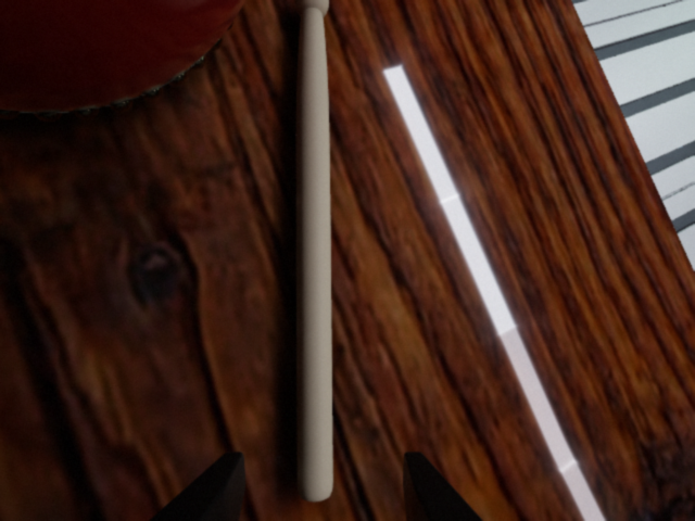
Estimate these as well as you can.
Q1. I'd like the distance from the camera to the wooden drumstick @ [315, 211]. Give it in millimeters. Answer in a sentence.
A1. Along the camera's viewing axis, the wooden drumstick @ [315, 211] is 172 mm out.

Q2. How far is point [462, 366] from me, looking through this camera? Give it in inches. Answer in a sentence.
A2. From where the picture was taken, point [462, 366] is about 7.9 in away.

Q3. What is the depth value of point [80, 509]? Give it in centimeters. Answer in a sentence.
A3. Point [80, 509] has a depth from the camera of 14.8 cm.

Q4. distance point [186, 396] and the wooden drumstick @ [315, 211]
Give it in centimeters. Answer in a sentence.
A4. Measured in 3D, the distance from point [186, 396] to the wooden drumstick @ [315, 211] is 9.1 cm.

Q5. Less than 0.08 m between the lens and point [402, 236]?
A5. No

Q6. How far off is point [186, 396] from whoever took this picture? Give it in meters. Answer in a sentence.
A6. The distance from the camera to point [186, 396] is 0.164 m.

